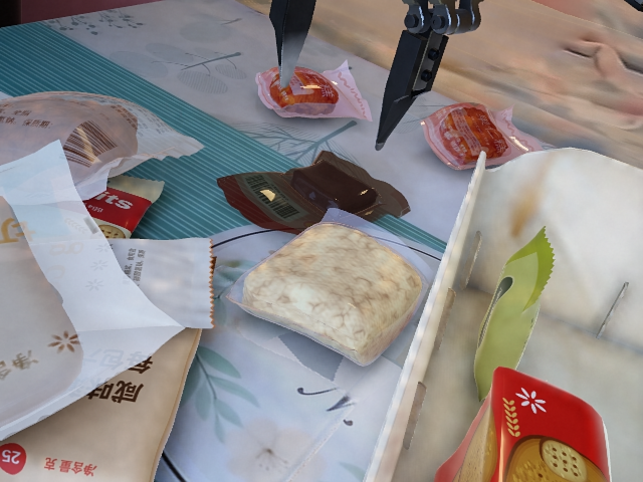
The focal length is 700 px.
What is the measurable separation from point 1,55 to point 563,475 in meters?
0.422

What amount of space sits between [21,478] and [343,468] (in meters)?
0.107

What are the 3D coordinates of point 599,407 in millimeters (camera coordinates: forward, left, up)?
(307, -122, -73)

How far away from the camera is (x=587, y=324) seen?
0.349 metres

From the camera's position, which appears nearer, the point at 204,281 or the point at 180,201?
the point at 204,281

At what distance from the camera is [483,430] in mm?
213

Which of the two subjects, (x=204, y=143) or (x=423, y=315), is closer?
(x=423, y=315)

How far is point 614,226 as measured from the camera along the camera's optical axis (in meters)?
0.323

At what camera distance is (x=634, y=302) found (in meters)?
0.336

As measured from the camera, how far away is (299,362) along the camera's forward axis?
0.291m

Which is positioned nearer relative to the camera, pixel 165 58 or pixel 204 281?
pixel 204 281

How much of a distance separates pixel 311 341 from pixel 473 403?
7.2 cm

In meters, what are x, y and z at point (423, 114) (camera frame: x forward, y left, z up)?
(0.537, -0.078, 0.096)

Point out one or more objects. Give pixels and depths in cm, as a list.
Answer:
- pink wrapped snack (339, 82): 52.1 cm
- translucent brown packet (355, 190): 38.8 cm
- green snack packet (507, 343): 27.7 cm

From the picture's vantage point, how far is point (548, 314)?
1.156ft

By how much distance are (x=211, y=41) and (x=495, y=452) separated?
448 mm

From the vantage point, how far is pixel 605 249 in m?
0.329

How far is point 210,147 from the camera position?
0.420m
